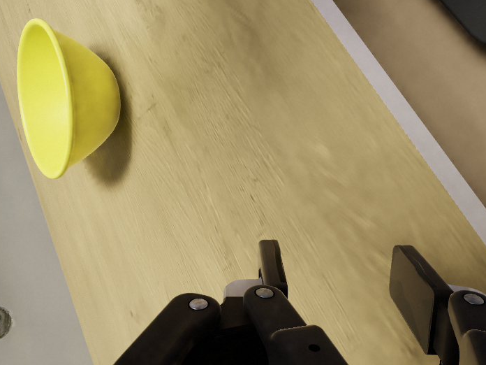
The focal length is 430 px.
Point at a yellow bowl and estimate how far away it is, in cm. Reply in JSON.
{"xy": [56, 70], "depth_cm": 52.1}
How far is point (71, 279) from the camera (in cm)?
70.7
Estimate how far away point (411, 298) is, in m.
0.144
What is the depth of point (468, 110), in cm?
33.5
